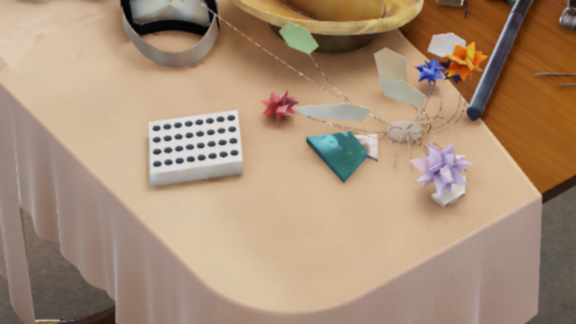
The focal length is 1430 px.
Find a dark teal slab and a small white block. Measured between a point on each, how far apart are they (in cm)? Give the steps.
Dark teal slab: at (332, 150), depth ≈ 194.6 cm
Small white block: at (193, 139), depth ≈ 194.2 cm
Gap across the image ≈ 18.9 cm
Depth gap = 194.6 − 194.2 = 0.4 cm
Straight-line distance = √(gap across the image² + depth gap²) = √(18.9² + 0.4²) = 18.9 cm
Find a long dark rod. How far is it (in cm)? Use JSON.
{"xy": [486, 89], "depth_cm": 203.7}
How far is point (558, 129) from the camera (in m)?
2.007
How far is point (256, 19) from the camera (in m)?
2.221
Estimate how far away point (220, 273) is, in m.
1.766
